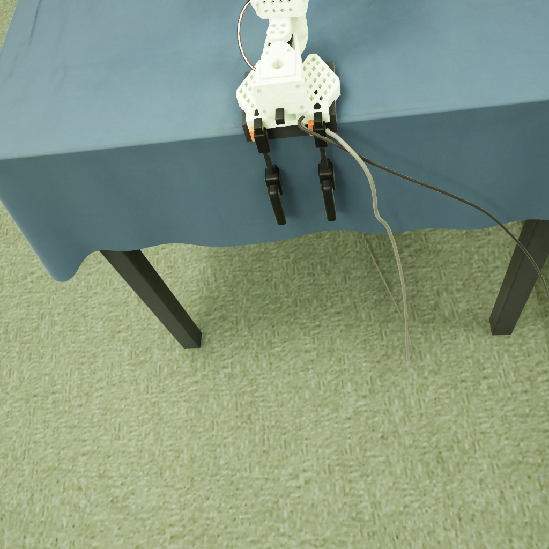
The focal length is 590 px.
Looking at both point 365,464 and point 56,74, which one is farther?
point 365,464

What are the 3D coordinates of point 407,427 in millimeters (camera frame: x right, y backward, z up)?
(266, -1173, -305)

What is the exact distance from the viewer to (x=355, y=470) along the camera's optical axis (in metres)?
1.15

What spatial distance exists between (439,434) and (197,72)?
32.87 inches

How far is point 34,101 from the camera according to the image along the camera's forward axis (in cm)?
71.6

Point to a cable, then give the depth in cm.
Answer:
[393, 244], 75.1 cm

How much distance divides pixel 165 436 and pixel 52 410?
282mm

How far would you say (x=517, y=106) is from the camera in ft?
1.95

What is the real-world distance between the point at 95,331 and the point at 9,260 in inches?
14.01

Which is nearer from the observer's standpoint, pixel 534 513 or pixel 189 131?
pixel 189 131

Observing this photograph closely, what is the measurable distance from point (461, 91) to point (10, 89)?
0.54 m

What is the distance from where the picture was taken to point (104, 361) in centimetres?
136.0

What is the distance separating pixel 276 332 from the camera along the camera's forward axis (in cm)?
131.8

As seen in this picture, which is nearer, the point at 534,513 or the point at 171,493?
the point at 534,513

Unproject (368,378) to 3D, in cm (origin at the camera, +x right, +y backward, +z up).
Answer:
(19.7, -123.3, -21.8)

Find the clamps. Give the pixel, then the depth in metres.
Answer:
[275, 198], 0.677 metres

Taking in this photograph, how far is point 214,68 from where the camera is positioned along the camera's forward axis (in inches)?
27.08

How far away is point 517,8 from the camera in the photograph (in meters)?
0.65

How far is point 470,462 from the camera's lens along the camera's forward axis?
1.12 m
